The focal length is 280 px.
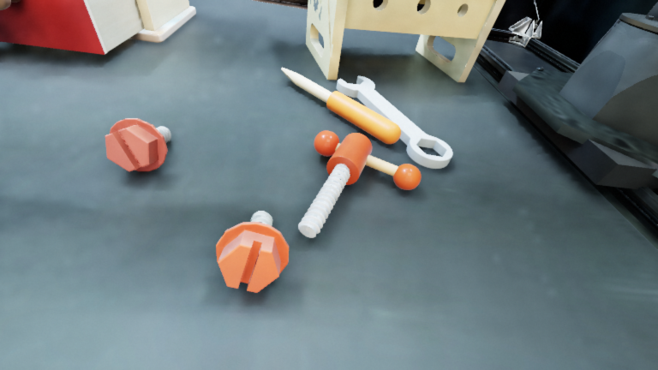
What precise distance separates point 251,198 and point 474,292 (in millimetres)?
144

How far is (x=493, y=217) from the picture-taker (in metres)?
0.20

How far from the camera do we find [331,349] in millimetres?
124

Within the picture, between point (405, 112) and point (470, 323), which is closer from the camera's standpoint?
point (470, 323)

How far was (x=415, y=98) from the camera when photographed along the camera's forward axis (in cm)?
33.3

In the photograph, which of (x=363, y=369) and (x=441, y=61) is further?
(x=441, y=61)

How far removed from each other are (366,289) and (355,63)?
33.1 cm

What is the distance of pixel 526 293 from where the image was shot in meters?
0.16

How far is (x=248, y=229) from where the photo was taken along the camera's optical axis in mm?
128

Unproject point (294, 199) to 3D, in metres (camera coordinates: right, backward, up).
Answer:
(-0.023, -0.187, -0.010)

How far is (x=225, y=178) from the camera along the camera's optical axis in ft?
0.63

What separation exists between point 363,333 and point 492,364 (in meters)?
0.06

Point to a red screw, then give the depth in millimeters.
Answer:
(239, 251), 119 millimeters

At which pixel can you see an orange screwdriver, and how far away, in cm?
[352, 111], 25.5 cm

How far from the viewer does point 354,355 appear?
12.4 cm

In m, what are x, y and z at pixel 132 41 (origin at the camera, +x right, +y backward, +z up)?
(-0.239, -0.336, 0.174)

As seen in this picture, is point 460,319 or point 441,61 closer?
point 460,319

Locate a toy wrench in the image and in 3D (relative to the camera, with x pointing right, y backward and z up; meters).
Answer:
(439, 146), at (0.098, -0.247, 0.035)

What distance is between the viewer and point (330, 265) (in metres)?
0.15

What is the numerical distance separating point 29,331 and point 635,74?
0.42 meters
